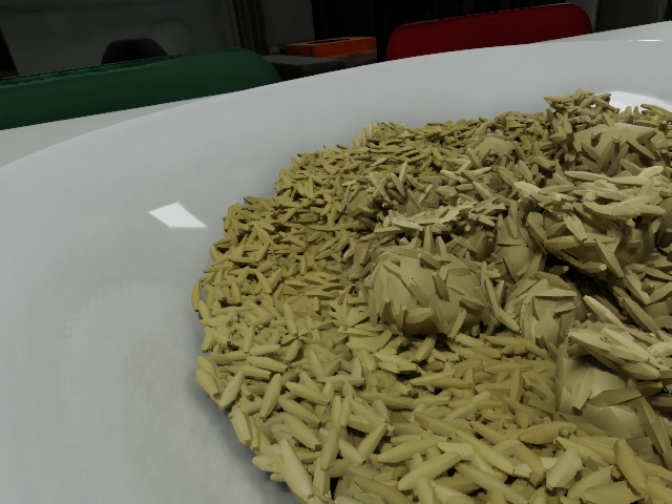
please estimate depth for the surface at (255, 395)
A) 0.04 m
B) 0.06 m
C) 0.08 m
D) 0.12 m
B
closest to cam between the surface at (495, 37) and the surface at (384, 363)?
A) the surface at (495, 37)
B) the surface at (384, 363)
B
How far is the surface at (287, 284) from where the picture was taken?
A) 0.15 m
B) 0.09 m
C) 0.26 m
B
